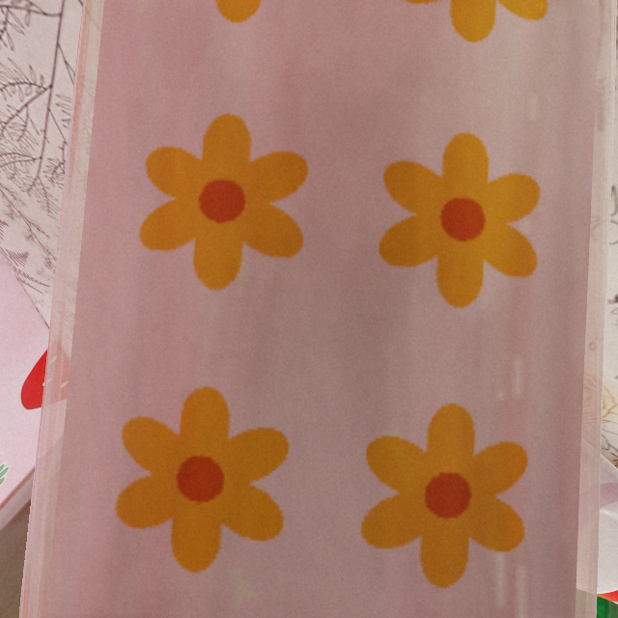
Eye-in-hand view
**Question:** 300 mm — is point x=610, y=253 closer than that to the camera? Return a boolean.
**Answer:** True

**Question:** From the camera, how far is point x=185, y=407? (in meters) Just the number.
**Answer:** 0.044

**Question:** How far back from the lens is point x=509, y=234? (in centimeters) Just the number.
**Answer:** 4.6

